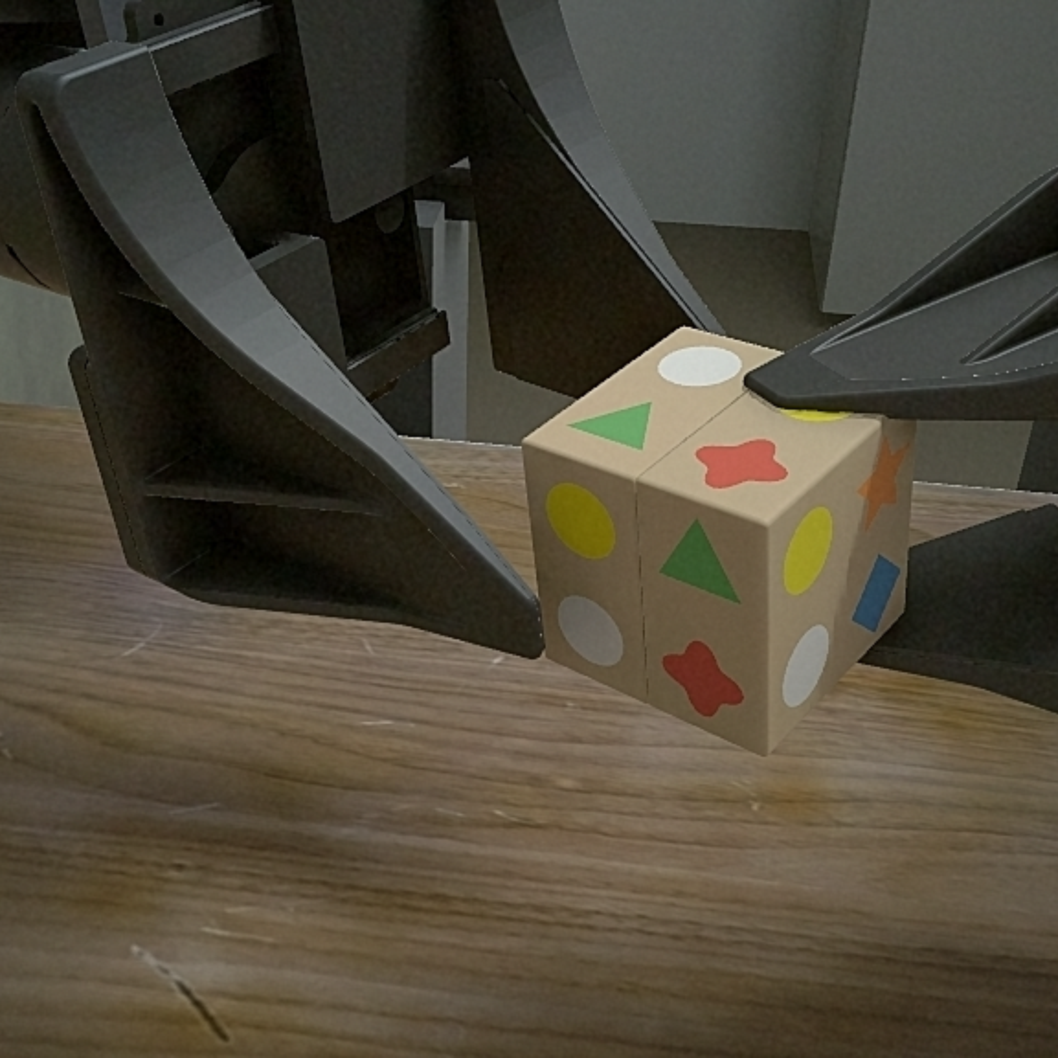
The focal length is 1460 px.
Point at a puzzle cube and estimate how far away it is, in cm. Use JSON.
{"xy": [779, 531], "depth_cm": 22.8}
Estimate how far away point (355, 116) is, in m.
0.292
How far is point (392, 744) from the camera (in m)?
0.415
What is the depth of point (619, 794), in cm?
39.9
